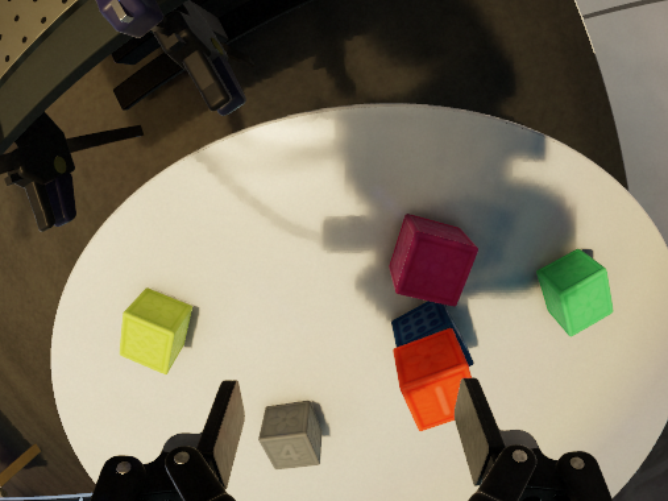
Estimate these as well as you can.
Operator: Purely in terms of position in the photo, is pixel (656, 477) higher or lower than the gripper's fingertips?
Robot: In the photo, pixel (656, 477) appears lower than the gripper's fingertips.
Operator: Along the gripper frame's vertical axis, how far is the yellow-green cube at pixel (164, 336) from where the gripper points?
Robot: In the end effector's frame, the vertical correction needed to align with the yellow-green cube at pixel (164, 336) is 8.3 cm down.
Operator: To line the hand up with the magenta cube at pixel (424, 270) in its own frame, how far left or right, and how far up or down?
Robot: The gripper should go 6.0 cm to the right and 1.8 cm down.
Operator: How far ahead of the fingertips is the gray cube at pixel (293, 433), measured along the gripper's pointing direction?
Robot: 15.1 cm ahead.
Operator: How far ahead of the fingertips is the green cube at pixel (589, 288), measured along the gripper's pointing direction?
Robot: 14.9 cm ahead.
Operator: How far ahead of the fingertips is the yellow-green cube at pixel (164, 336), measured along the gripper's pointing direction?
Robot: 14.8 cm ahead.
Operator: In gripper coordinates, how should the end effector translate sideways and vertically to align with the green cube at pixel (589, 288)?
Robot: In the gripper frame, pointing the fingers straight at the green cube at pixel (589, 288) calls for a shift of 21.9 cm to the right and 3.5 cm down.
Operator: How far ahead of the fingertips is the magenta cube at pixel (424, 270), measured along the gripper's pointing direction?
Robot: 14.9 cm ahead.
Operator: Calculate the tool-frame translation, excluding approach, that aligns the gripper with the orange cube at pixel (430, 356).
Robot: To center the orange cube at pixel (430, 356) on the tool axis, the gripper moves 6.5 cm to the right and 7.9 cm down.
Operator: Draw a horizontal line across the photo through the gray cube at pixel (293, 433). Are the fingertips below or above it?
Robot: The fingertips appear above the gray cube at pixel (293, 433) in the photo.
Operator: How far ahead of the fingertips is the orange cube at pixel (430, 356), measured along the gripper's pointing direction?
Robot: 11.9 cm ahead.
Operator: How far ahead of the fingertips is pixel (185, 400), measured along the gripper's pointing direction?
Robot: 20.1 cm ahead.
